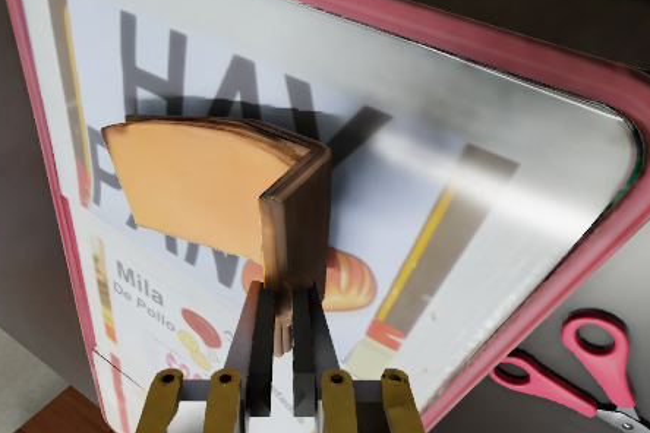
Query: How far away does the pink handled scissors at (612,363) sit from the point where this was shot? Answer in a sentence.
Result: Seen from the camera, the pink handled scissors at (612,363) lies at a depth of 8.7 inches.
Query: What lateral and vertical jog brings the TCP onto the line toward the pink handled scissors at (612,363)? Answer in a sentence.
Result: For a straight-on approach to the pink handled scissors at (612,363), shift the end effector 7.3 inches right and 1.7 inches down.
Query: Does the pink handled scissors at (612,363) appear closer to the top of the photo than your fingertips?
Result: No.
